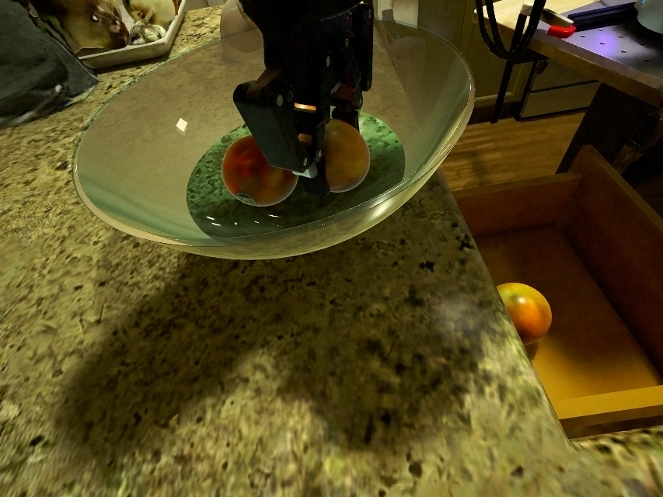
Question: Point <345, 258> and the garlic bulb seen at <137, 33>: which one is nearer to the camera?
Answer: point <345, 258>

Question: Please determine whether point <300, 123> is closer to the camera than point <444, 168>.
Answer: Yep

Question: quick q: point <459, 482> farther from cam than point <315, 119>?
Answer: Nope

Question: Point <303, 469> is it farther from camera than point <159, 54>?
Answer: Nope

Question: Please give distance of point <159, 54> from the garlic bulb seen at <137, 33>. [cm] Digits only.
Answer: 4.2

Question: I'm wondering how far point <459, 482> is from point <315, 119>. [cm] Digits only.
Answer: 22.8

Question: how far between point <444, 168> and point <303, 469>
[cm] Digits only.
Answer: 165.8

